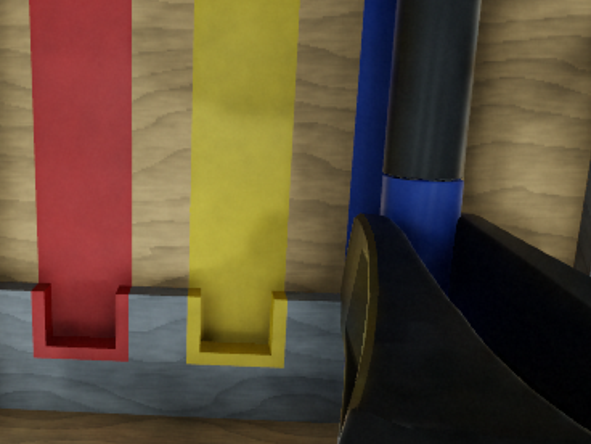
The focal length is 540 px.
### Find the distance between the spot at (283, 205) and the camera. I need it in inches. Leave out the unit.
4.9

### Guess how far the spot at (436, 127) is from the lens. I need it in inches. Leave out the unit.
4.3

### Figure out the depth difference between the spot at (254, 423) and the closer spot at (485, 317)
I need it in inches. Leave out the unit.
0.9

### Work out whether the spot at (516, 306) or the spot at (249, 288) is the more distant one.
spot at (249, 288)

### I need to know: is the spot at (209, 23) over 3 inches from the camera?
yes

